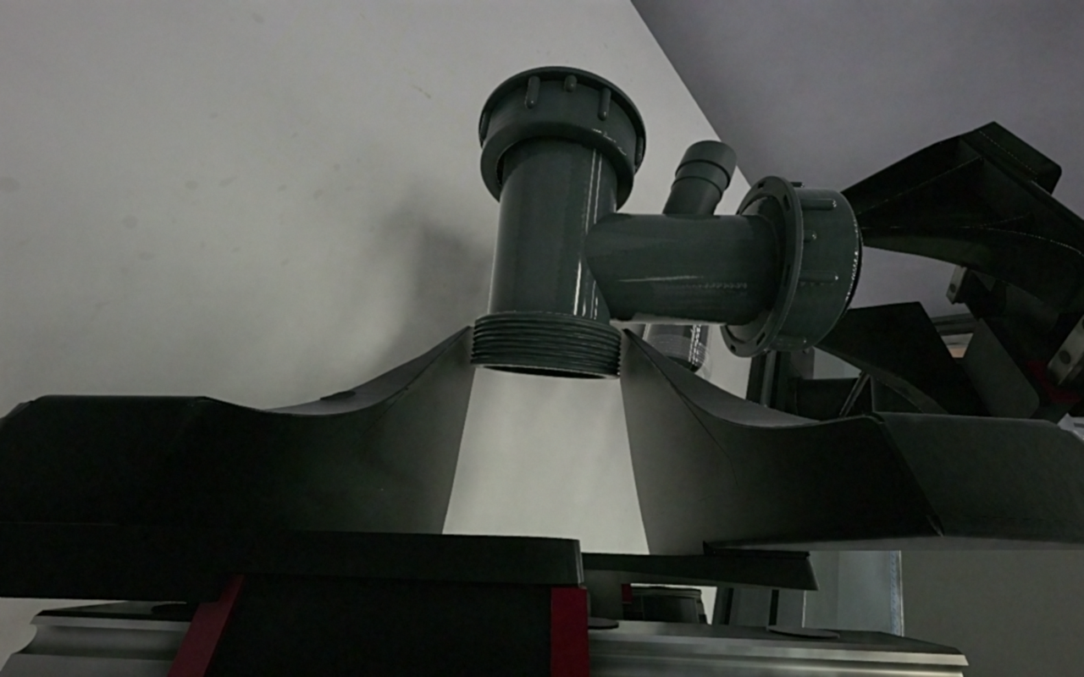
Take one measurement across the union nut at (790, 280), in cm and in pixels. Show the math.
True span ≈ 5.9 cm
Endpoints: (781, 351), (803, 183)
Span in the image = sqrt((803 - 781)^2 + (351 - 183)^2) = 169 px
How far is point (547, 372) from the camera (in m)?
0.163
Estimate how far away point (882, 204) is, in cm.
17.9
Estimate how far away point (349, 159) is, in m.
0.189
